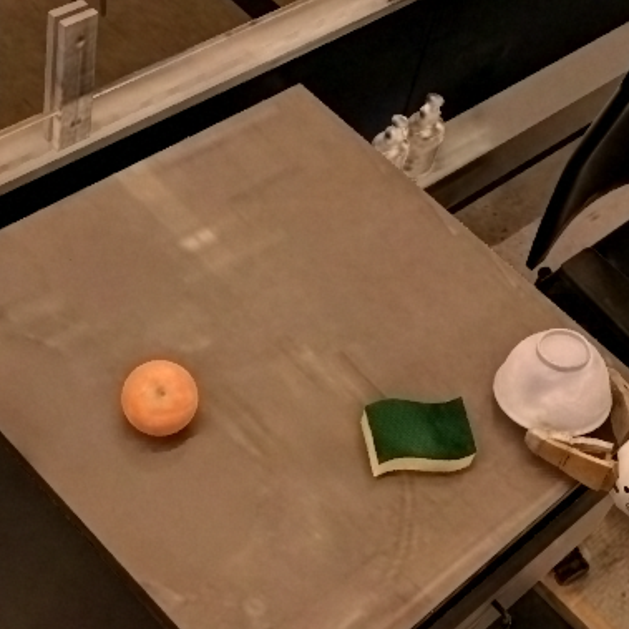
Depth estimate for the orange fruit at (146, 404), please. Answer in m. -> 1.33 m
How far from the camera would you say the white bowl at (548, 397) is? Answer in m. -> 1.40 m
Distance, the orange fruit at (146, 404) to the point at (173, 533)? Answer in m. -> 0.13 m
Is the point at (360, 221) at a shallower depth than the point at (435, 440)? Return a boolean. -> false
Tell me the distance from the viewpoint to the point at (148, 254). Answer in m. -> 1.53 m
